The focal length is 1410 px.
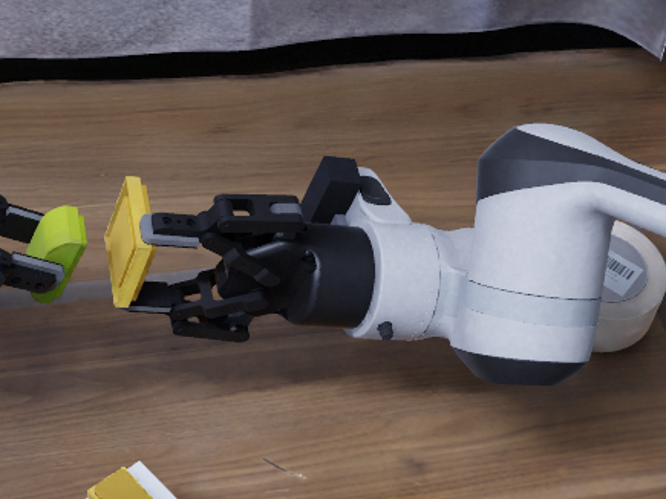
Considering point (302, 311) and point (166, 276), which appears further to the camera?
point (166, 276)

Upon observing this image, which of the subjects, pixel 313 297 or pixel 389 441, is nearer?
pixel 313 297

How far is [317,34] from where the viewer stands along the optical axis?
133.5 centimetres

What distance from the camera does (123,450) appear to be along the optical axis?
112.0 cm

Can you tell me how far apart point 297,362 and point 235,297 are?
0.656 ft

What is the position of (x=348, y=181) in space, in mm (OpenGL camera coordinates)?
(11, 50, -1035)

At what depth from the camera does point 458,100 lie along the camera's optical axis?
55.74 inches

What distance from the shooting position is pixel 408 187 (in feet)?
4.370

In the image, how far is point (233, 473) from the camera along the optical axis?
1116mm

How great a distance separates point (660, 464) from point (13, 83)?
696 millimetres

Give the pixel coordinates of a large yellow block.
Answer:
[123,236]

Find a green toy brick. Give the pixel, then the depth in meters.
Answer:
[60,231], 0.925 meters

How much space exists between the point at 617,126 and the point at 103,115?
0.507 m

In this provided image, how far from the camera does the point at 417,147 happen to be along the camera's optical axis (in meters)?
1.367

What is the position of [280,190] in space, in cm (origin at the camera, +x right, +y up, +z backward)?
(-4.8, 5.4, -131.3)

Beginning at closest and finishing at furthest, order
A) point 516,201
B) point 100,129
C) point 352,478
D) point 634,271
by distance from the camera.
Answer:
point 516,201 < point 352,478 < point 634,271 < point 100,129

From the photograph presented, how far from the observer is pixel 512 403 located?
46.67 inches

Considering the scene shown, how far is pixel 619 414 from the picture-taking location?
118.9cm

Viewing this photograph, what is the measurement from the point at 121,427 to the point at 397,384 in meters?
0.229
